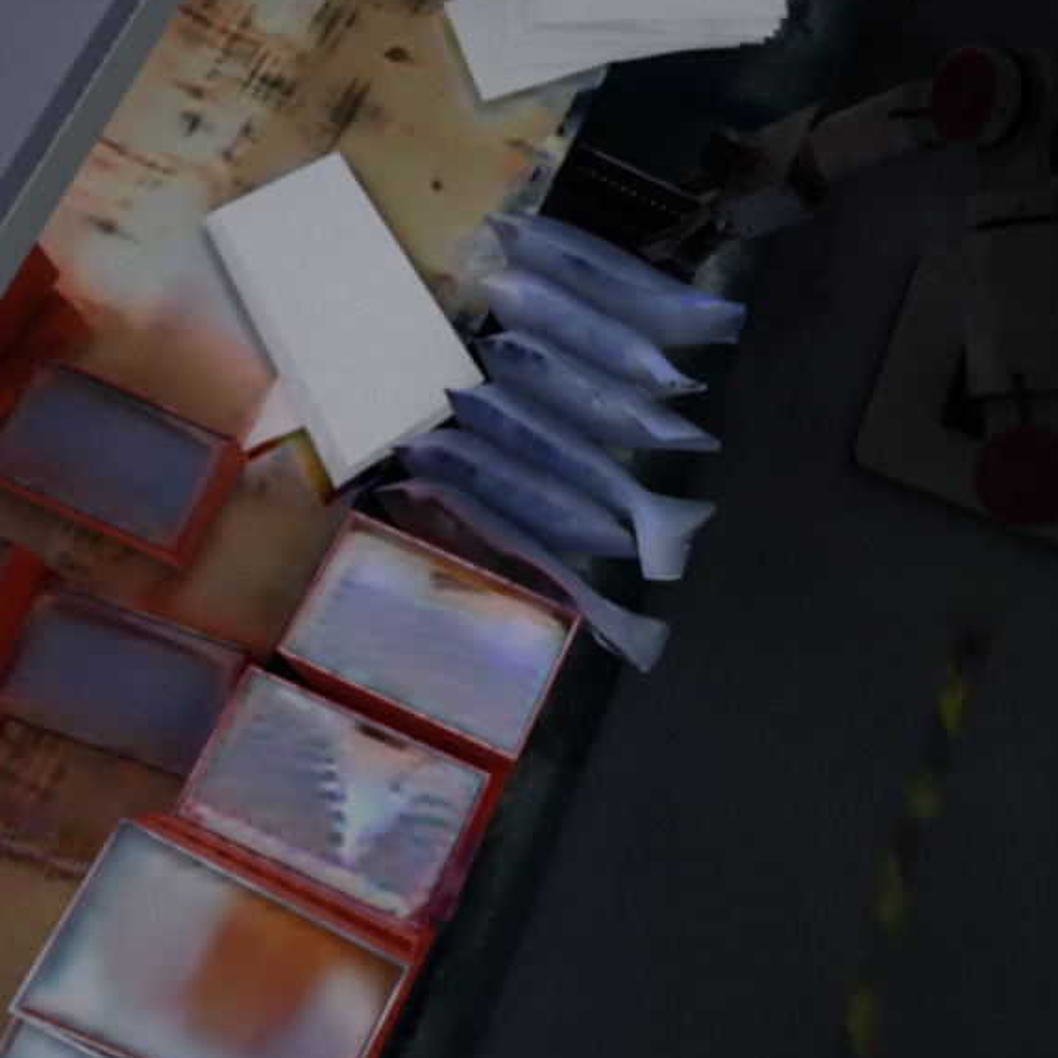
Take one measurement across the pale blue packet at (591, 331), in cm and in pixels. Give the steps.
Actual span: about 18.3 cm
Opposite edges: (482, 281), (676, 370)
Span in pixels = sqrt((676 - 482)^2 + (370 - 281)^2) = 213 px
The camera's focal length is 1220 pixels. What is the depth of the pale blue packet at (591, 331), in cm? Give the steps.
Depth = focal length * actual span / span in pixels = 1220 * 18.3 / 213 = 104.8 cm
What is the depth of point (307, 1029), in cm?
65.3
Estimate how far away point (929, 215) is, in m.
2.069
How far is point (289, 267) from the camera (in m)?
1.103
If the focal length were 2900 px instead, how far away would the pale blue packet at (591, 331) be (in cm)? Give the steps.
Depth = focal length * actual span / span in pixels = 2900 * 18.3 / 213 = 249.2 cm
